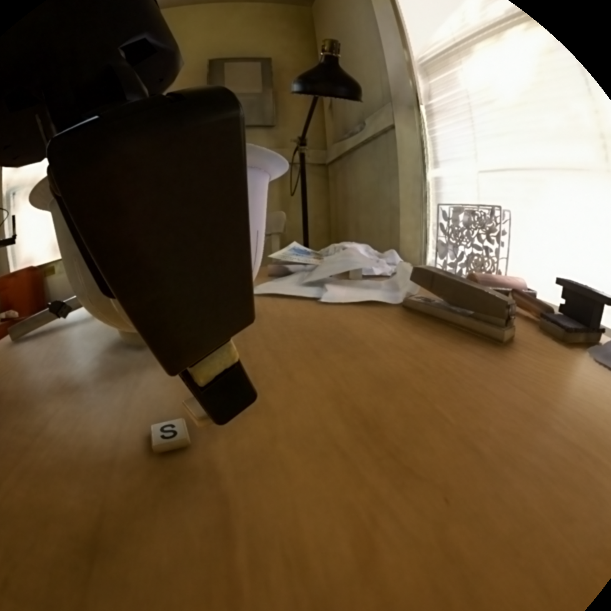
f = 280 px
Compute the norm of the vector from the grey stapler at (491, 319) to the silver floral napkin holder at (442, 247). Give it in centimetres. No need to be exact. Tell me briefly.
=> roughly 33 cm
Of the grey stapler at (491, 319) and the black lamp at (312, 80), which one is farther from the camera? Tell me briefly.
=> The black lamp is the more distant one.
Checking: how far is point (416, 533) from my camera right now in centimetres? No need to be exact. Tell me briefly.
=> 7 cm, roughly.
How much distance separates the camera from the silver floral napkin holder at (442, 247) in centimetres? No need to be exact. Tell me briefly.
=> 53 cm or so.
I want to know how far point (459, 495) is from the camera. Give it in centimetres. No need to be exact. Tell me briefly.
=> Estimated at 8 cm.
